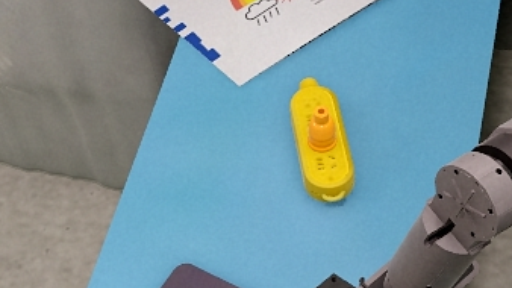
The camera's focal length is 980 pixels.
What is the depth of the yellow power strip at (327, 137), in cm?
113.4
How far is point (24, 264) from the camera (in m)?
2.211
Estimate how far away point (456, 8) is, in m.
1.272
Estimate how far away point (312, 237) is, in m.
1.118
